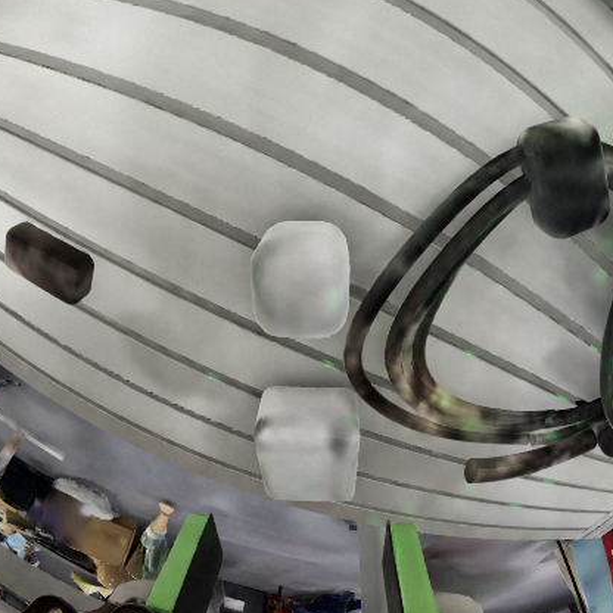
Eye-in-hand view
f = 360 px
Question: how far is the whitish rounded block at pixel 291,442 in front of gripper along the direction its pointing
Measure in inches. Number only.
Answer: 1.0

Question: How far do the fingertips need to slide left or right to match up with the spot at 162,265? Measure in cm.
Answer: left by 5.1

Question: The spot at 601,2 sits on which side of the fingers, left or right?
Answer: right

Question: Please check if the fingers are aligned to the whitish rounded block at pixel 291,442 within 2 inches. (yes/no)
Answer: Yes.

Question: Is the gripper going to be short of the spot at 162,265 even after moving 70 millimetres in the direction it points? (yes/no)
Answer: No.

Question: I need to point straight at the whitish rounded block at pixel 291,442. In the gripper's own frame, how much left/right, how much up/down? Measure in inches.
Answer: left by 0.2, up by 0.9

